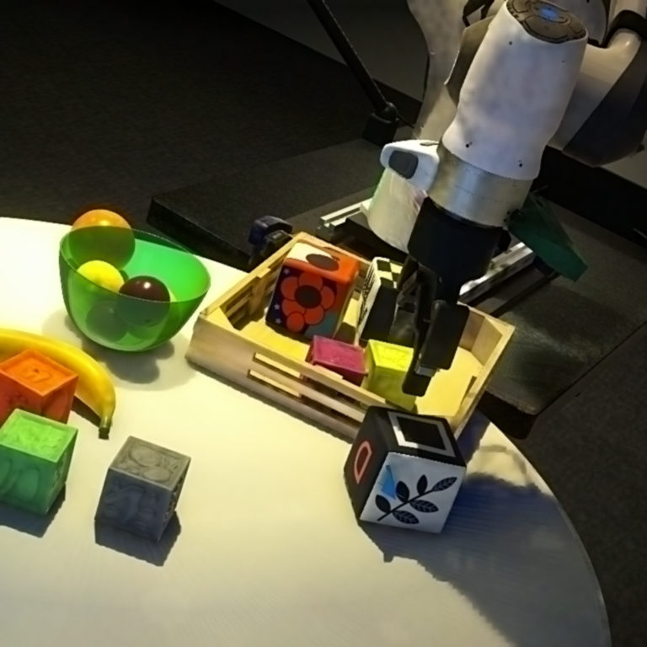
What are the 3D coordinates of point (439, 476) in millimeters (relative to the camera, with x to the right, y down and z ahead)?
(102, 134, 1082)

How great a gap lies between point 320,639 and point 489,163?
1.332 ft

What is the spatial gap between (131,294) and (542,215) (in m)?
0.39

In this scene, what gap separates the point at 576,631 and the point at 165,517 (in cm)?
36.8

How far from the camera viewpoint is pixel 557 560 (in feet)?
3.75

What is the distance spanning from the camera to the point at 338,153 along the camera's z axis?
205.0 centimetres

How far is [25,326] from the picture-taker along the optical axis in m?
1.22

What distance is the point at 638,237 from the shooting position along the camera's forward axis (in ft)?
6.93

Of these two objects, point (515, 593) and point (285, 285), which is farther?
point (285, 285)

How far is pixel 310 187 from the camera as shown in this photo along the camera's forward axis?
1.88 metres

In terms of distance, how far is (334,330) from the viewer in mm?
1356

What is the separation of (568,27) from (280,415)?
0.47 meters

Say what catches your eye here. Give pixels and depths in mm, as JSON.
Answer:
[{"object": "gray cube", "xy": [141, 489], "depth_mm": 972}, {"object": "green bowl", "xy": [87, 307], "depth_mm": 1176}, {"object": "green cube", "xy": [34, 457], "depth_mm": 953}]

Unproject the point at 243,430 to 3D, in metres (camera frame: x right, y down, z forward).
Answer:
(-0.076, 0.101, 1.173)

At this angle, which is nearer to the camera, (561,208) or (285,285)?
(285,285)

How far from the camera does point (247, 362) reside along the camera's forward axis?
1.23 meters

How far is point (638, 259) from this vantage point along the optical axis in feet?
6.76

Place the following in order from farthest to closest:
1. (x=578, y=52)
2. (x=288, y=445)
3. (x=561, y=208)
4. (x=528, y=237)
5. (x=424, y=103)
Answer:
(x=561, y=208), (x=424, y=103), (x=288, y=445), (x=528, y=237), (x=578, y=52)
